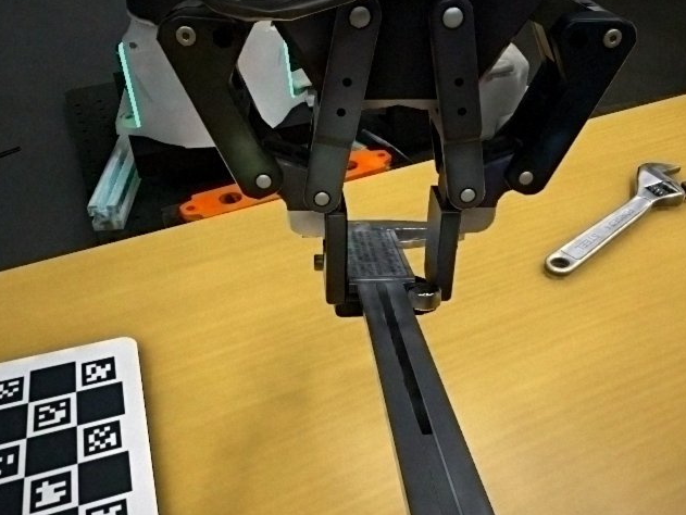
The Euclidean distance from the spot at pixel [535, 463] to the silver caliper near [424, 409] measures 0.138 metres.
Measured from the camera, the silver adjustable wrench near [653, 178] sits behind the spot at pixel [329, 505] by 0.159 metres.
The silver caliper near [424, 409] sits 0.159 metres from the camera.
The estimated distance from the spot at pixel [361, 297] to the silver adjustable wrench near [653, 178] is 0.289 metres.
